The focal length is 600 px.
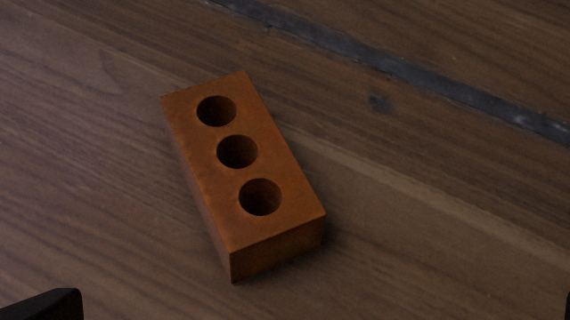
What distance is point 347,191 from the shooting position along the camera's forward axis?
0.33m

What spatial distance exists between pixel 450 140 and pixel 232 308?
161mm

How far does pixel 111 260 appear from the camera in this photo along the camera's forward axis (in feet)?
1.00

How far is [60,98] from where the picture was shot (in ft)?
1.18

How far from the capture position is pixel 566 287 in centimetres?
30.6

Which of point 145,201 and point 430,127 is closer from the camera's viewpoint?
point 145,201

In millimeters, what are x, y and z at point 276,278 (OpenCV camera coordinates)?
(-4, 60, 302)

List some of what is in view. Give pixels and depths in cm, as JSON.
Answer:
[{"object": "brown block", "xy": [228, 165], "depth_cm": 32.4}]

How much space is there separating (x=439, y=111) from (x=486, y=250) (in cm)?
9.3

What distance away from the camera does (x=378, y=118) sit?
14.21 inches

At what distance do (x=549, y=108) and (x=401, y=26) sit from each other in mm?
109

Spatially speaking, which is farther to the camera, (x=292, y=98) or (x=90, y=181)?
(x=292, y=98)

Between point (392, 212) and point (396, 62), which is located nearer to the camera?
point (392, 212)

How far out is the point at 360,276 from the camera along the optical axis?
0.30m

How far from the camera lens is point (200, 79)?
0.37 metres

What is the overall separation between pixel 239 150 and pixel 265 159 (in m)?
0.03

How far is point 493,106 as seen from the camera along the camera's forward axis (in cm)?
37.0

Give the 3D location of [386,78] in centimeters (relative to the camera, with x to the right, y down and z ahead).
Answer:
(6.4, -5.2, 37.9)
